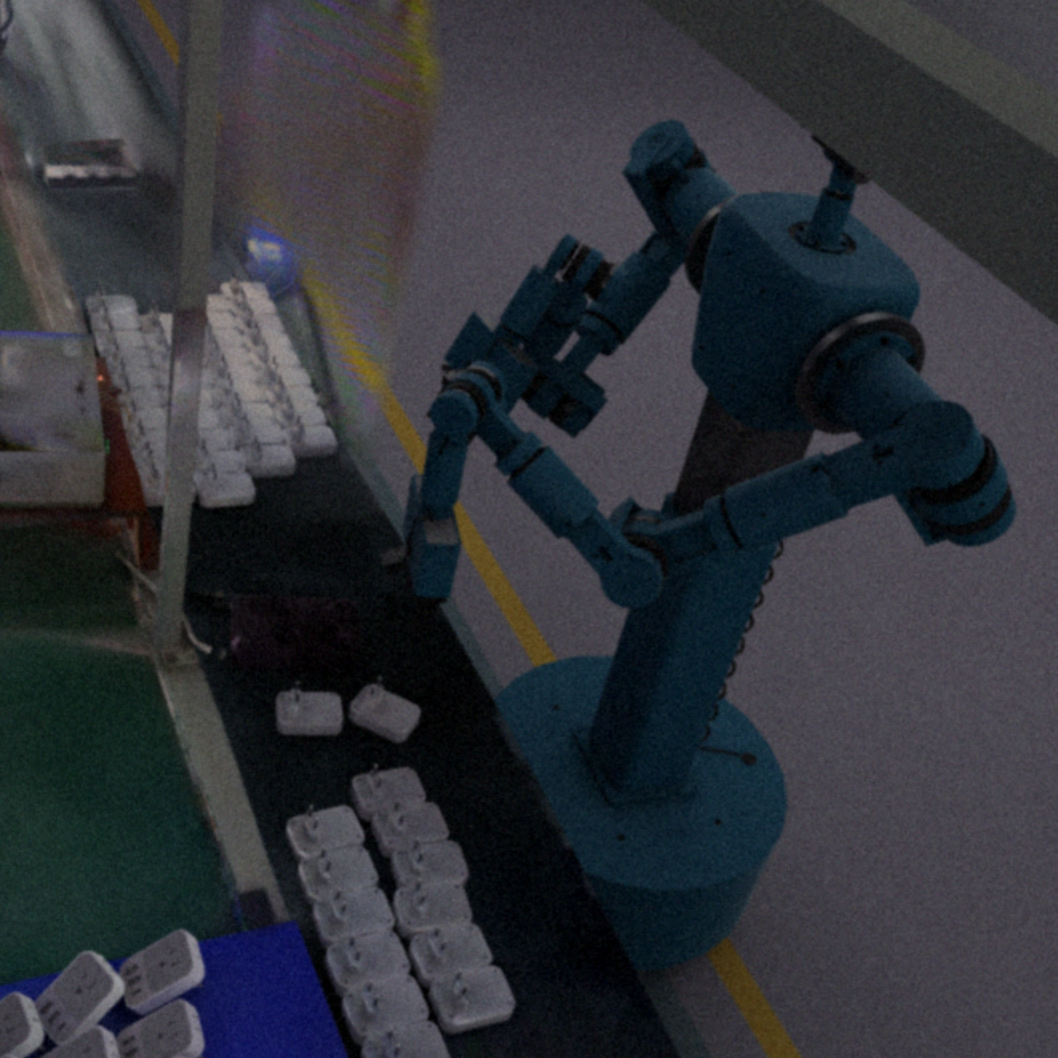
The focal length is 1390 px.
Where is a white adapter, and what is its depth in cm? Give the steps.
Pixel: (318, 707)
Endpoints: (274, 707), (341, 707)
Size in the image = 341 − 274 = 67 px
Actual size ≈ 8.7 cm
Depth = focal length × actual size ÷ size in the image = 1390 × 8.7 ÷ 67 = 180.5 cm
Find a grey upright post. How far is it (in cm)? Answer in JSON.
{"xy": [168, 612], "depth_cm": 183.5}
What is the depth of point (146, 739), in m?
1.762
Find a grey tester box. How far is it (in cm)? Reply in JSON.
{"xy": [2, 392], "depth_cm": 190.2}
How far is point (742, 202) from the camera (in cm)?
189.6
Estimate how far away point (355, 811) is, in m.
1.719
